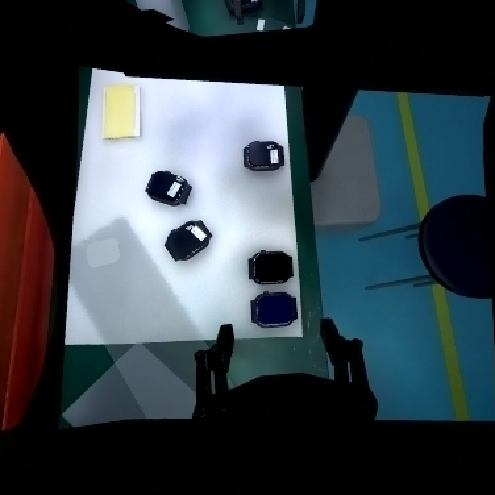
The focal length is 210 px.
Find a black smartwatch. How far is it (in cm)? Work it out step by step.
Position in the image: (198, 237)
Edge pixels: (169, 252), (206, 226)
Size in the image = √((206 - 169)² + (252 - 226)²) = 45 px
Actual size ≈ 5.5 cm
Depth = focal length × actual size / size in the image = 210 × 5.5 / 45 = 25.7 cm
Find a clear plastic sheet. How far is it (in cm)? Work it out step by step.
Position in the image: (138, 296)
Edge pixels: (105, 345), (179, 302)
Size in the image = √((179 - 105)² + (345 - 302)²) = 86 px
Actual size ≈ 10.0 cm
Depth = focal length × actual size / size in the image = 210 × 10.0 / 86 = 24.4 cm
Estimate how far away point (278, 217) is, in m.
0.285
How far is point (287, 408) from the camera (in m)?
0.102
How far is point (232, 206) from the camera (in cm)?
28.7
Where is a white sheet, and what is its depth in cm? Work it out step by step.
Position in the image: (204, 121)
Edge pixels: (76, 197), (294, 217)
Size in the image = √((294 - 76)² + (217 - 197)²) = 219 px
Actual size ≈ 29.9 cm
Depth = focal length × actual size / size in the image = 210 × 29.9 / 219 = 28.7 cm
